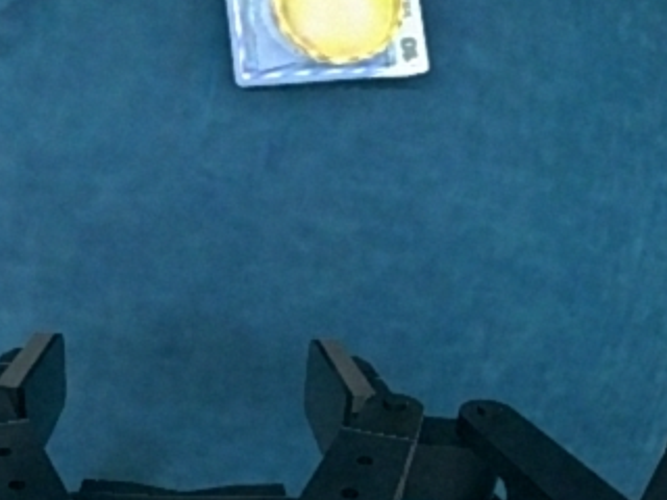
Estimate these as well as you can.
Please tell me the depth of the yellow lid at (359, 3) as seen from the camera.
About 7.7 in from the camera.
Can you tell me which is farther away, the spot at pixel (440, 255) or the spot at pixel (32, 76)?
Looks like the spot at pixel (440, 255).
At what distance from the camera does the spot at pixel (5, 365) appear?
About 4.6 in.
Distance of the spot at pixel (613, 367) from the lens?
Depth: 11.5 in.
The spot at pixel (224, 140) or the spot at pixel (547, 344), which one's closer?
The nearer one is the spot at pixel (224, 140).
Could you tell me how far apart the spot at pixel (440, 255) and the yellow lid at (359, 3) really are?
They're about 4.4 in apart.
